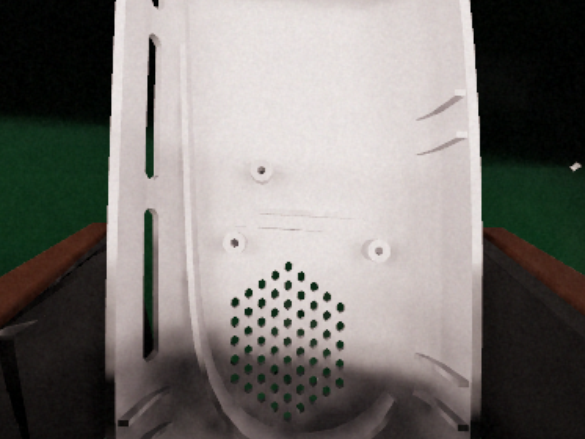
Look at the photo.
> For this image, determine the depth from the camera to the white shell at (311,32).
approx. 7.5 cm
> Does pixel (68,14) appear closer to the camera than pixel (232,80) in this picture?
no
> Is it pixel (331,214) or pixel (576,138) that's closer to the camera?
pixel (331,214)
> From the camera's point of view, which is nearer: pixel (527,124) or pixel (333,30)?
pixel (333,30)
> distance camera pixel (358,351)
approx. 7.1 cm
